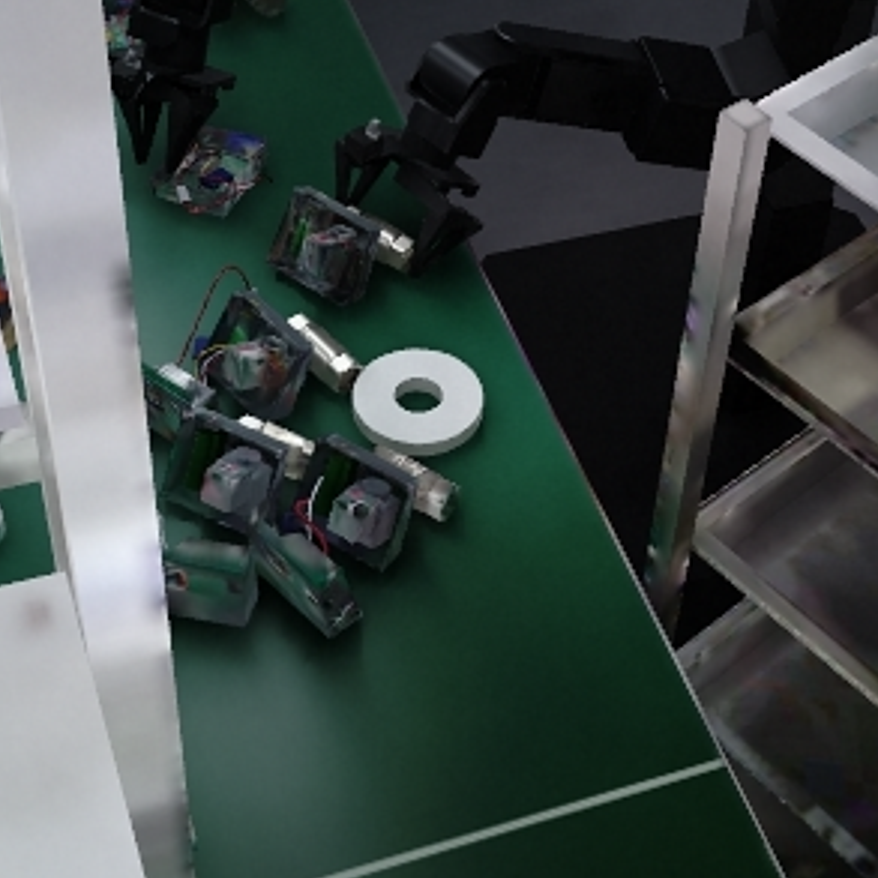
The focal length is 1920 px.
Question: Camera-to-white tape roll at (x=424, y=436) range? No need to be exact.
Answer: 1.6 m.

Question: Give your best guess for how wide the white tape roll at (x=424, y=436) is. No need to be exact.
Answer: 0.1 m.

Question: How far is the grey valve housing at (x=319, y=241) from where the picture was taken? No need to be exact.
Answer: 1.7 m.

